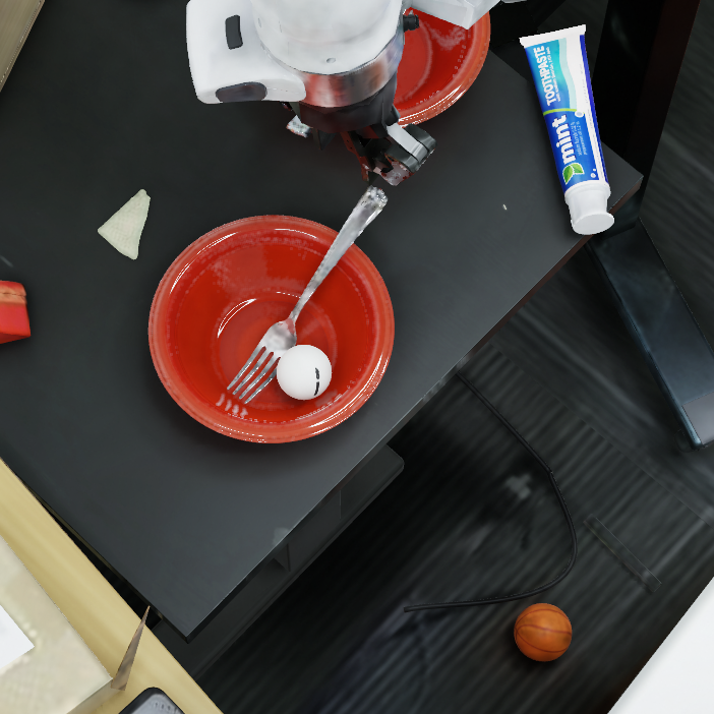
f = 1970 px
The depth of the white ball at 307,367 is 1.41 meters.
distance from the blue toothpaste tube at 558,50 to the basketball at 548,643 is roughly 0.76 meters
The estimated depth of the spot at pixel 517,142 from the camera is 1.52 meters.
Going straight from the spot at pixel 493,340 to the small brown cardboard box at 28,687 covers 1.06 meters.
The blue toothpaste tube at 558,50 sits 1.53 meters from the camera.
The camera depth at the spot at pixel 650,417 is 2.23 meters.
